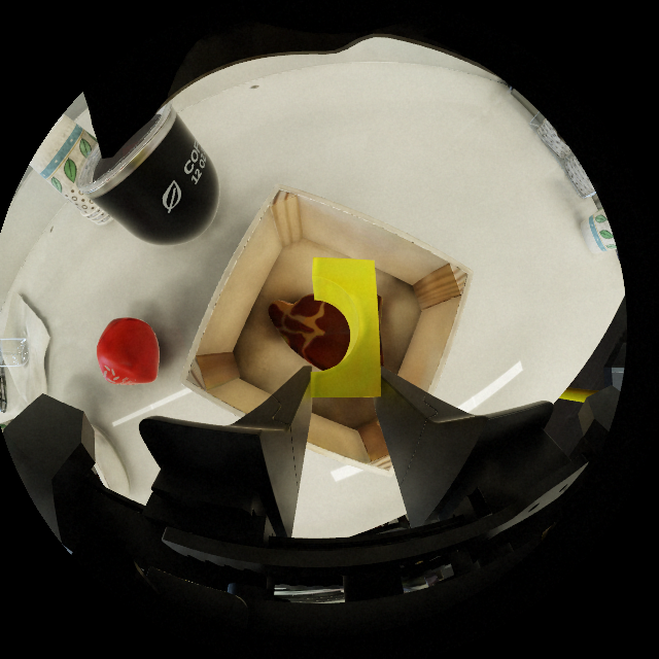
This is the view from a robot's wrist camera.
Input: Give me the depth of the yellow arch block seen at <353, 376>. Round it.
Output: 9 cm
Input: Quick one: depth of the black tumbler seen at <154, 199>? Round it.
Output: 10 cm
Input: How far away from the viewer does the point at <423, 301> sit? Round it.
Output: 17 cm
